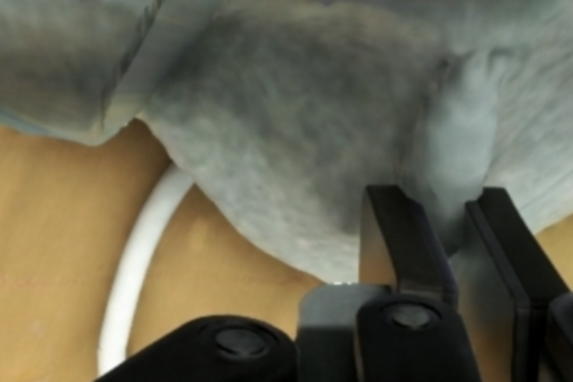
Estimate the distance from the fingertips to the white cord at pixel (x=145, y=235).
The separation between the fingertips and the white cord at pixel (x=145, y=235) measures 6.6 cm.

